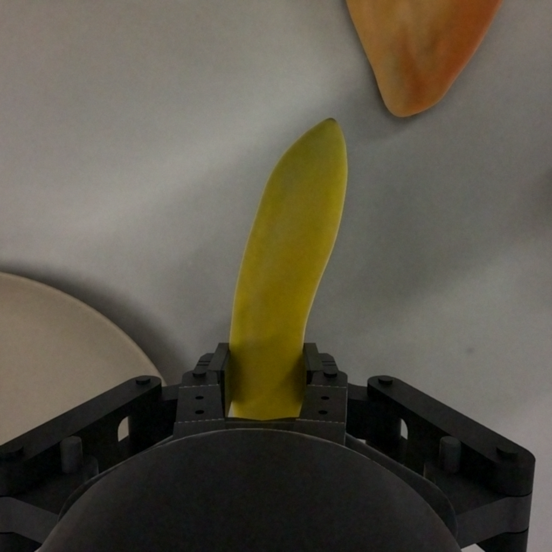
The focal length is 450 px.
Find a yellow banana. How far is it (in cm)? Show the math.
Pixel: (262, 320)
Edge pixels: (242, 258), (321, 275)
Size in the image = sqrt((321 - 242)^2 + (275 - 258)^2) = 81 px
True size: about 3.2 cm
Depth = focal length * true size / size in the image = 450 * 3.2 / 81 = 17.8 cm
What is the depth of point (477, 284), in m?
0.255
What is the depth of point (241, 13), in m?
0.231
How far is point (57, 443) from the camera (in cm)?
11.3
